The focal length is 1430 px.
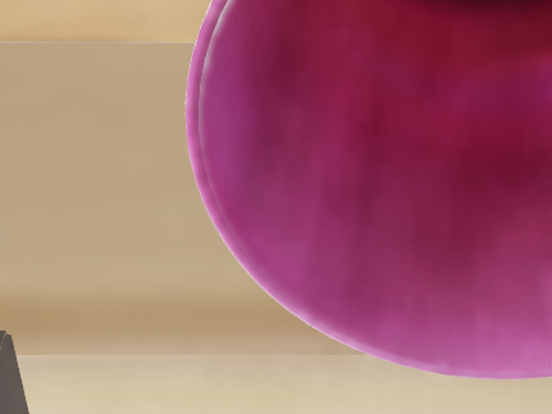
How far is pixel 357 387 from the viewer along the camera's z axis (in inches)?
14.87

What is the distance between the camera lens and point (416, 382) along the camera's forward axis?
376mm

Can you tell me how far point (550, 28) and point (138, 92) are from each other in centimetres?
27.1

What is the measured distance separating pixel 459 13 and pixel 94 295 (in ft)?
0.642

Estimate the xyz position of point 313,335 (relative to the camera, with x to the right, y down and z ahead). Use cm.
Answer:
(1.0, 3.5, 38.5)

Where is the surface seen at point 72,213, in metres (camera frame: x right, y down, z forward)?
(-0.061, 0.002, 0.434)

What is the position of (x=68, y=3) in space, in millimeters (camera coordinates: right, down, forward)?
(-35, -35, 248)

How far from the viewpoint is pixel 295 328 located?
38.8 centimetres

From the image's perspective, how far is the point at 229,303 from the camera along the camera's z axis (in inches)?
15.66

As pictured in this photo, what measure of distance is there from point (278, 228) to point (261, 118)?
1.5 cm

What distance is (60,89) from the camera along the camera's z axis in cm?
48.8

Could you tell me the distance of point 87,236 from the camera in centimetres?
42.5

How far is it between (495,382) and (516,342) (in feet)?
0.637

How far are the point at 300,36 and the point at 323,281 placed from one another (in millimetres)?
40

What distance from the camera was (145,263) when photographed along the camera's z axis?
414mm

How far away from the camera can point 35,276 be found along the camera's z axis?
1.352 feet

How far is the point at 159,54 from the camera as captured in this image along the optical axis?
503mm
